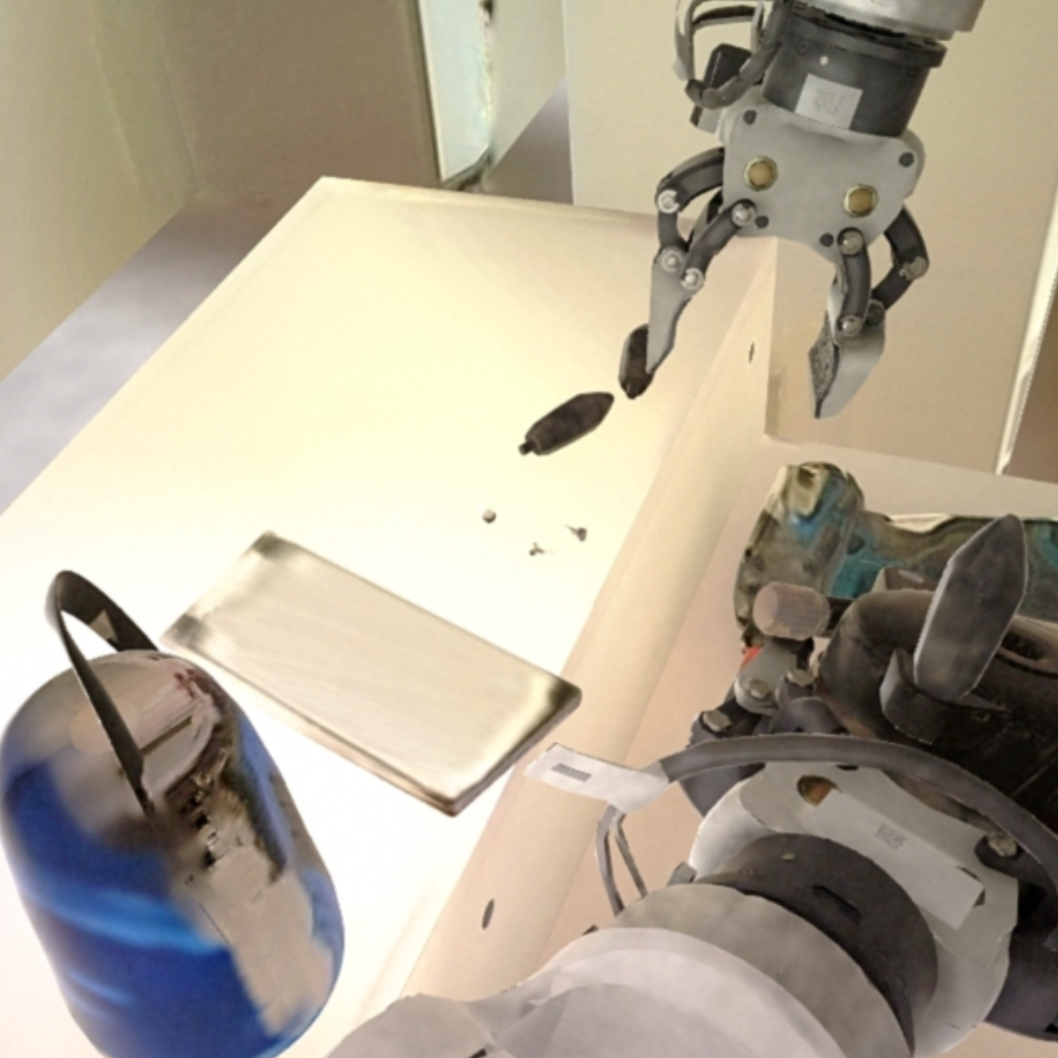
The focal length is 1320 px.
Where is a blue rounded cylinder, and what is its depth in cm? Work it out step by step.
Position in the image: (148, 941)
Edges: (16, 888), (276, 762)
Size in pixels = sqrt((276 - 16)^2 + (888 - 762)^2) = 289 px
Real size: about 8.2 cm
Depth = focal length * real size / size in pixels = 1320 * 8.2 / 289 = 37.5 cm
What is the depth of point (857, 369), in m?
0.524
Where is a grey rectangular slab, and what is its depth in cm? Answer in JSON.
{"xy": [330, 621], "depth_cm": 55.7}
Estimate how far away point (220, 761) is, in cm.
37.0
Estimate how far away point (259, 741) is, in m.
0.398
